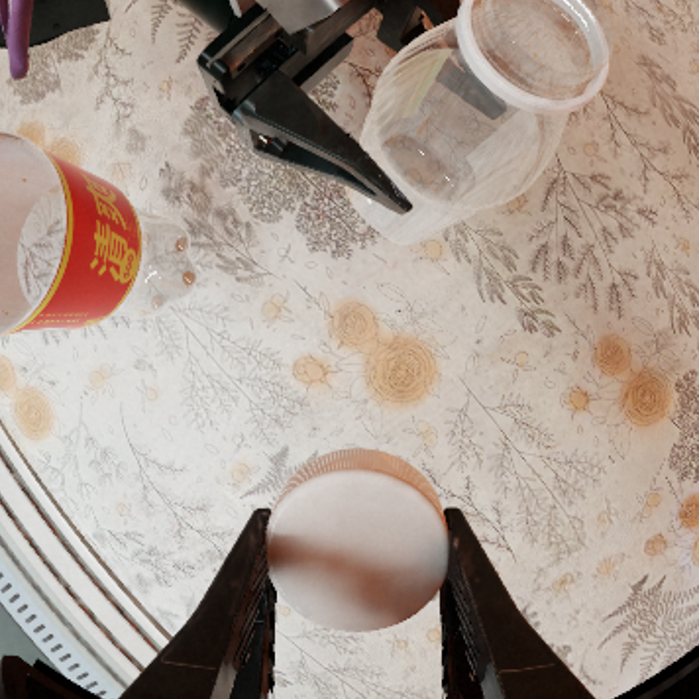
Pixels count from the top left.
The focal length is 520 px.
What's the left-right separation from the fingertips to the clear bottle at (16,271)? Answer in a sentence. In the left-right direction, the clear bottle at (16,271) is displaced from the claw by 10.2 cm to the left.
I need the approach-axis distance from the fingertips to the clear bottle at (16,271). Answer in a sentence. In the gripper's forward direction, the gap from the tips to the clear bottle at (16,271) measures 5.4 cm.
